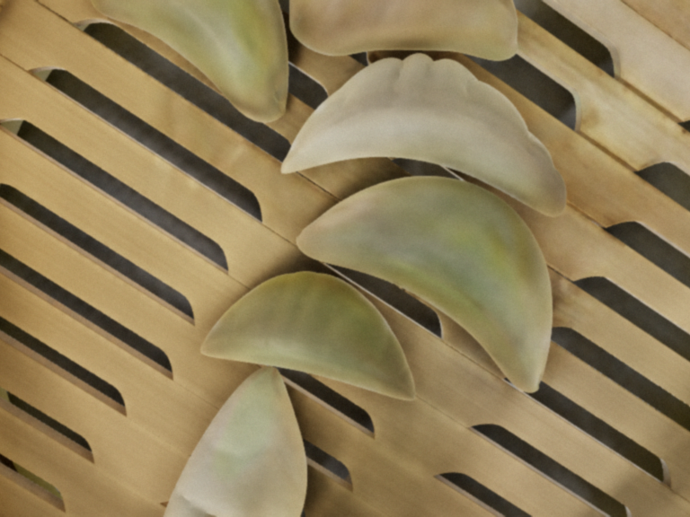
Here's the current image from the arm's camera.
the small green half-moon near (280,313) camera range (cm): 12.8
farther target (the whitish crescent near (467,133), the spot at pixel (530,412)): spot at pixel (530,412)
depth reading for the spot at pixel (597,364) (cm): 17.7
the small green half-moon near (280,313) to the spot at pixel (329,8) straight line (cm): 5.9
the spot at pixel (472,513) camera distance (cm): 15.3
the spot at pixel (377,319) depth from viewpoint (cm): 13.3
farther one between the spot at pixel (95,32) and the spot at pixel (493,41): spot at pixel (95,32)
